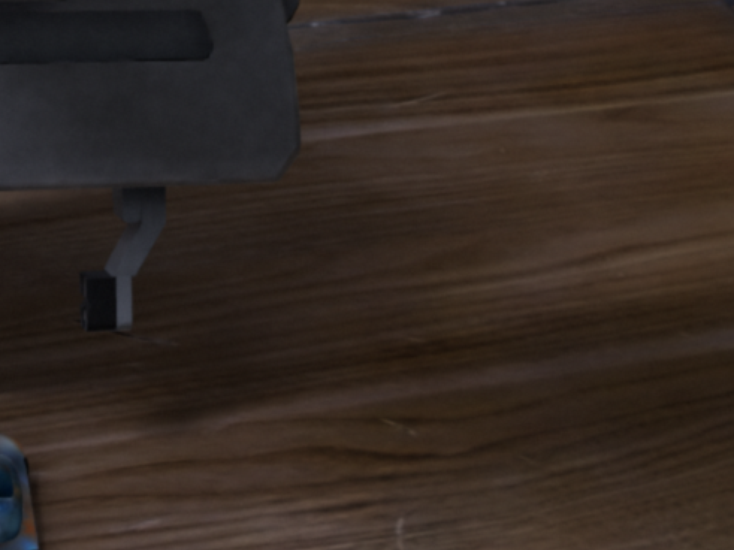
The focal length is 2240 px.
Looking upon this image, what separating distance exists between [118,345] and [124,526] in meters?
0.099

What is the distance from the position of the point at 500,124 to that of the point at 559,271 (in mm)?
112

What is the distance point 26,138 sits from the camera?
67.9cm

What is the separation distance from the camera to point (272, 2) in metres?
0.694

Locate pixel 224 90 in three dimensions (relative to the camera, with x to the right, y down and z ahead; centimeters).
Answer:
(-4.4, -5.7, 69.4)

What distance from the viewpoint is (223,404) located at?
770 mm

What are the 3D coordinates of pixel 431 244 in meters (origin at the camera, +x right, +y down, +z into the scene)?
(0.025, -0.012, 0.872)

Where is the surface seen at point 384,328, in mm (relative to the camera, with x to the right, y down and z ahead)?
(6, 19, 821)

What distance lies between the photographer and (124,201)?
69.8 centimetres

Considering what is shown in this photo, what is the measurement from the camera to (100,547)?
0.700m

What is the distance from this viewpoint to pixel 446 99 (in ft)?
3.190

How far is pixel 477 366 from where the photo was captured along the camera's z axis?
80.7 cm

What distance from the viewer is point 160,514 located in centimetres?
71.7

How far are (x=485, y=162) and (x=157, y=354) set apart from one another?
20.1cm

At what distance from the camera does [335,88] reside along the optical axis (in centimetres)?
96.9

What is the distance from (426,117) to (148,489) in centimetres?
28.4
